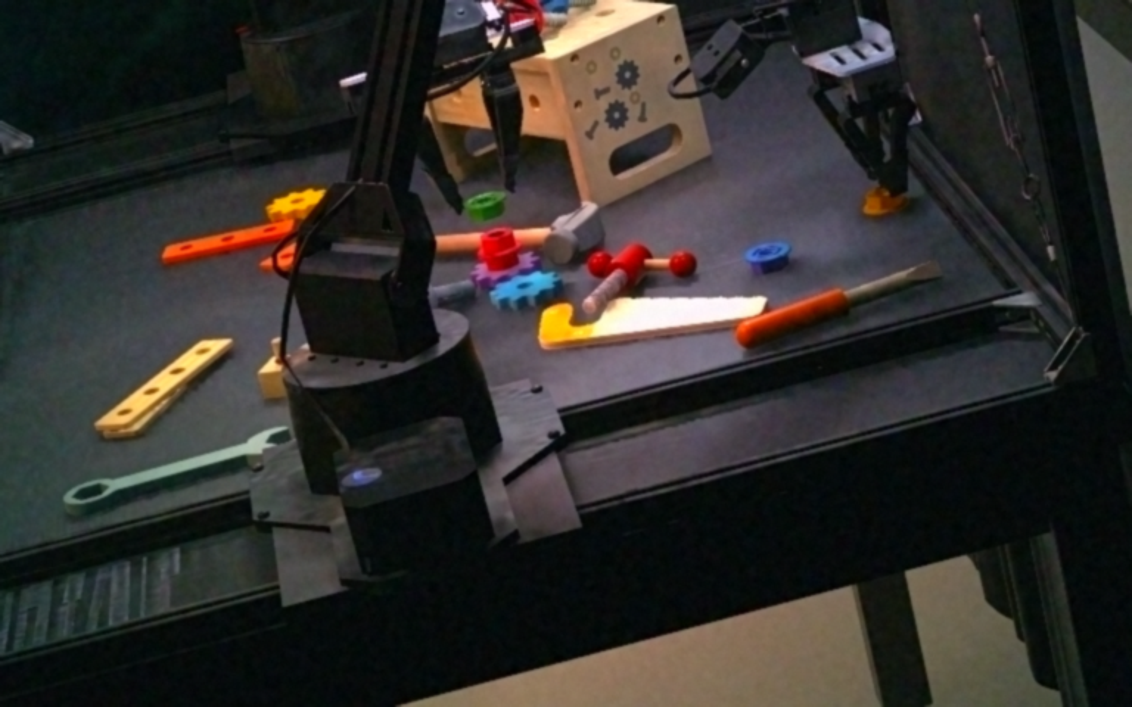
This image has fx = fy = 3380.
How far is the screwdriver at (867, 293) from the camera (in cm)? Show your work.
Actual span ~ 15.5 cm
Opposite edges: (737, 339), (940, 268)
Span in pixels = sqrt((940 - 737)**2 + (339 - 268)**2) = 215 px
Depth = focal length * actual span / span in pixels = 3380 * 15.5 / 215 = 243.7 cm
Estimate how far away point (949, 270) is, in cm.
234.3
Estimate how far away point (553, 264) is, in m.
2.550
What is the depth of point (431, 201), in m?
2.771
